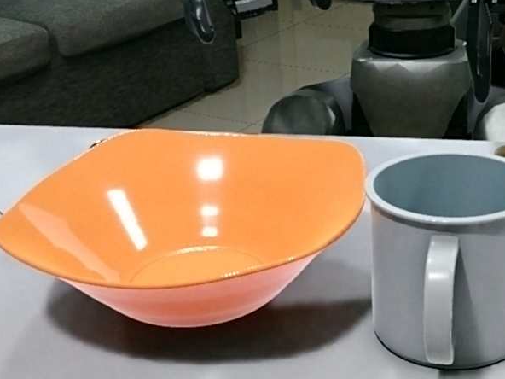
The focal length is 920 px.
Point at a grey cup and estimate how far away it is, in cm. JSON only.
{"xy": [442, 257], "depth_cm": 41.0}
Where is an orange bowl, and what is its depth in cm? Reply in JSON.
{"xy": [262, 195], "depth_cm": 58.1}
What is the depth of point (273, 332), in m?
0.49
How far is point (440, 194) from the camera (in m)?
0.50
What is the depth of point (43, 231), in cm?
51.3
